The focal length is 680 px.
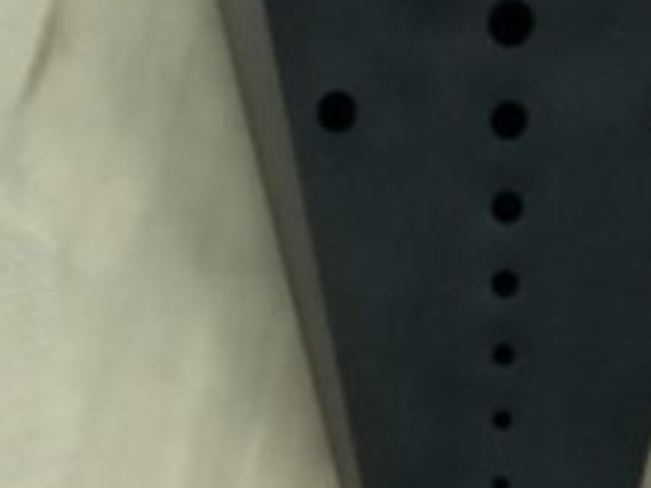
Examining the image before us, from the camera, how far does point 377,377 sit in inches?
6.19

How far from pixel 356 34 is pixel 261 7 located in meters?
0.02

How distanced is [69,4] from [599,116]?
5.78 inches

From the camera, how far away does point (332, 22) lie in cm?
15.5

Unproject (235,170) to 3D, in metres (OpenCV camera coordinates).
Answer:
(-0.025, -0.020, 0.189)

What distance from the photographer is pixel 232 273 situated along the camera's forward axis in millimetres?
185

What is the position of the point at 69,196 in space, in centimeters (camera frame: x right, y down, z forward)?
(-7.1, -1.3, 18.8)

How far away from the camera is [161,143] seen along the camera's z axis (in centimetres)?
19.0

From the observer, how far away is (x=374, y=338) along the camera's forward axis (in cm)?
15.7

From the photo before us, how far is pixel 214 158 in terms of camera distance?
7.47 inches

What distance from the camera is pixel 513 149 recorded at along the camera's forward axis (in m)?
0.16

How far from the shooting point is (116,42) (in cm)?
19.5
